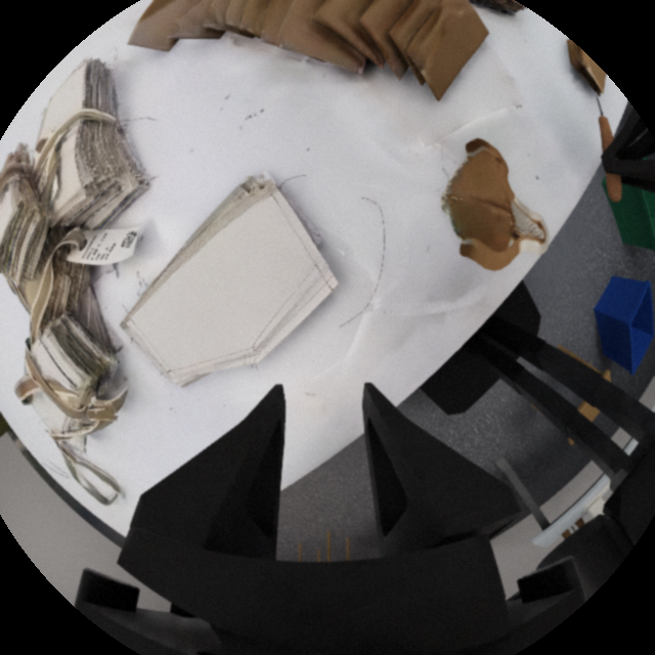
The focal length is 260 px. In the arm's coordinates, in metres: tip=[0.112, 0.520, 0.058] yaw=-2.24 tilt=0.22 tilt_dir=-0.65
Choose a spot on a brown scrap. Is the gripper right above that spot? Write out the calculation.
Brown scrap: at (491, 207)
Spot straight below the gripper: (323, 328)
Offset right in the image ≈ 0.136 m
Offset up in the image ≈ 0.102 m
Image right, in the arm's axes = (cos(yaw), sin(yaw)) = (cos(-2.24), sin(-2.24)) = (-0.620, -0.784)
Image up, in the arm's axes = (-sin(yaw), cos(yaw)) = (0.784, -0.620)
Move = offset right × image right + offset up × image up = 0.136 × (-0.620, -0.784) + 0.102 × (0.784, -0.620) = (-0.004, -0.170) m
Target = tip + move = (0.112, 0.520) + (-0.004, -0.170) = (0.108, 0.350) m
Length of the move = √((-0.004)² + (-0.170)²) = 0.170 m
Lined up (within 0.02 m)? 0.170 ≥ 0.02, so no
